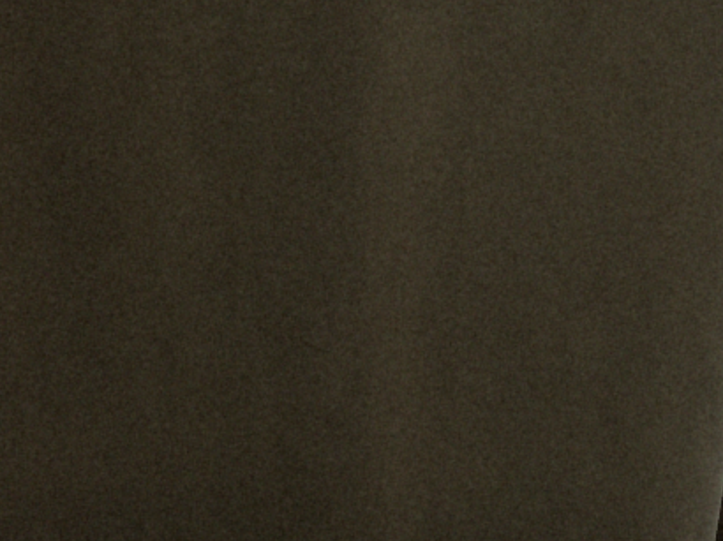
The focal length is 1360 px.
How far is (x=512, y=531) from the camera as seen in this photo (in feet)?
0.271

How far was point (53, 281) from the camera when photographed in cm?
7.2

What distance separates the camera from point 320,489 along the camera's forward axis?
7.7 cm

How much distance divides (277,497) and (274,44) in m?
0.026

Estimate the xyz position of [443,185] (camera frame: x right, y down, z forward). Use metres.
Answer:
(0.004, -0.004, 0.072)

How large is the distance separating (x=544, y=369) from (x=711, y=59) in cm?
2.1

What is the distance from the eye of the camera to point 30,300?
73 mm

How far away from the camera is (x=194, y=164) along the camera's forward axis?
2.71 inches

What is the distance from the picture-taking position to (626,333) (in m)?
0.083

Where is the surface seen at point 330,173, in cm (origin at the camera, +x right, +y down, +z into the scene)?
(-0.2, -0.5, 7.0)

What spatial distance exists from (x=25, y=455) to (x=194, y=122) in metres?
0.023

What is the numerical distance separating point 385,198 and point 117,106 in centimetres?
1.5

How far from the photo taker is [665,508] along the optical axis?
9.2 centimetres

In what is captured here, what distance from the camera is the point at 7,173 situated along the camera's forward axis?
0.070m

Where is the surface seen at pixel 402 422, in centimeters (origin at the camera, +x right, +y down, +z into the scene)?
(0.2, 0.9, 7.7)

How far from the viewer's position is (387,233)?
2.83 inches
